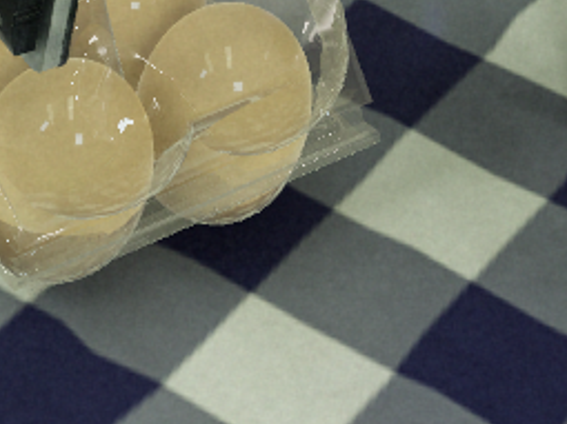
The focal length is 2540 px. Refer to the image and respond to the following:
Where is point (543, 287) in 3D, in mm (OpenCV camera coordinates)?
(68, 20, 661)

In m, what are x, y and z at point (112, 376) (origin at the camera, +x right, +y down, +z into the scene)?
(-0.042, 0.041, 0.627)

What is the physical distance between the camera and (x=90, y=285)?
0.649 m

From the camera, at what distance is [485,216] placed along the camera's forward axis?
0.680m

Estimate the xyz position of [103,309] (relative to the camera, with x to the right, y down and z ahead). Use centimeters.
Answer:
(-4.6, 2.5, 64.3)

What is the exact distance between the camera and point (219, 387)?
626mm

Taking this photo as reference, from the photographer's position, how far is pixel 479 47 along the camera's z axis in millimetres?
733

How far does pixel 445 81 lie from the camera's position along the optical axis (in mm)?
721

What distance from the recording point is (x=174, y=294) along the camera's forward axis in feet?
2.130

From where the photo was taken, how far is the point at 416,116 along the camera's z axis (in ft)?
2.323

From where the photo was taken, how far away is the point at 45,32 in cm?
56.0

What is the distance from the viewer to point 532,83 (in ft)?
2.371
